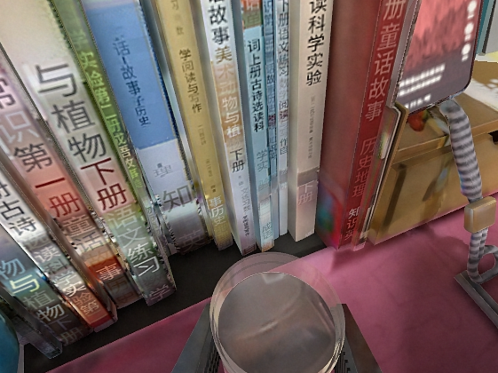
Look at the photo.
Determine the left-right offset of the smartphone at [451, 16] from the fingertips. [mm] right: 105 mm
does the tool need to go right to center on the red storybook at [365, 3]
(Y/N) Y
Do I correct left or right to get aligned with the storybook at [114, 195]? left
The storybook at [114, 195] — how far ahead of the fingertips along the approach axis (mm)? 25 mm
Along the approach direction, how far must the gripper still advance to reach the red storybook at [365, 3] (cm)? 1.8 cm
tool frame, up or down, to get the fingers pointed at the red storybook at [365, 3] up
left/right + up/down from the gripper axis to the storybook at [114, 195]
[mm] left: 82 mm, up: 57 mm
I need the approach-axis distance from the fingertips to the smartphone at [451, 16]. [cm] 8.0 cm
